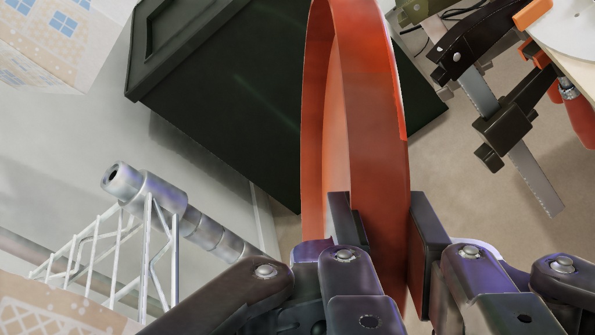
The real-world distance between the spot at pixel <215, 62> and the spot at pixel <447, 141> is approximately twenty-seven inches.
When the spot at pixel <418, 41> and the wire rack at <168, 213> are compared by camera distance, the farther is the spot at pixel <418, 41>.
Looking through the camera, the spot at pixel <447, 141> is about sixty-three inches away.
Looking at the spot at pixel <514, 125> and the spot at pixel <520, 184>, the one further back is the spot at pixel <520, 184>.
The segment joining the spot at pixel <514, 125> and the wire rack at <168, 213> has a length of twelve inches.
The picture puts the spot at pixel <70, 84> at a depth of twenty-four inches.
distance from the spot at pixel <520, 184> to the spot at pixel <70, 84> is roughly forty-four inches
